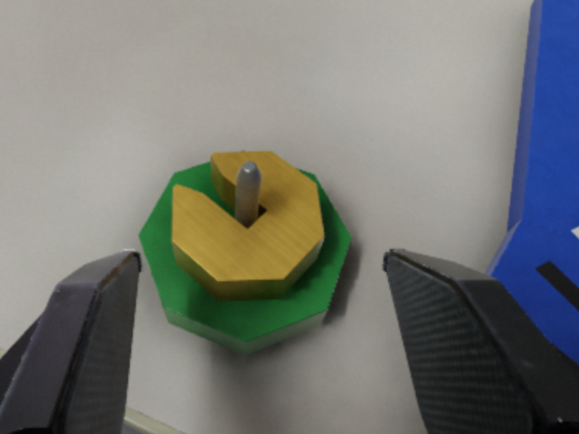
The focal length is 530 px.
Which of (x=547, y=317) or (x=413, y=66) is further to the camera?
(x=413, y=66)

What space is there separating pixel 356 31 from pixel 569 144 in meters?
0.081

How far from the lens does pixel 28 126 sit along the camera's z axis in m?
0.164

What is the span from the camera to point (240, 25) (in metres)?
0.196

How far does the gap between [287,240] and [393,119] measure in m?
0.075

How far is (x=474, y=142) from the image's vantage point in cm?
17.8

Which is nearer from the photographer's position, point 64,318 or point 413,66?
point 64,318

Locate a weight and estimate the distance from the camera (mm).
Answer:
[242,263], 120 mm

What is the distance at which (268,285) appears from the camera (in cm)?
12.2

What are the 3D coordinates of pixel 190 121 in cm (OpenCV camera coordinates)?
(-3.3, -3.2, 17.1)

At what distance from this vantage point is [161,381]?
130mm

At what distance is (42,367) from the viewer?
0.195 feet

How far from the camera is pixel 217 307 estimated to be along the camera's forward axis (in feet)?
0.420

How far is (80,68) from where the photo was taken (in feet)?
0.585

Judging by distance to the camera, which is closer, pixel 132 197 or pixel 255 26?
pixel 132 197

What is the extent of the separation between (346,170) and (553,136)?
60 mm

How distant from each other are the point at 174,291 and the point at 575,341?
0.095m

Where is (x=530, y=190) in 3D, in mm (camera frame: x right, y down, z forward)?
(65, -8, 155)
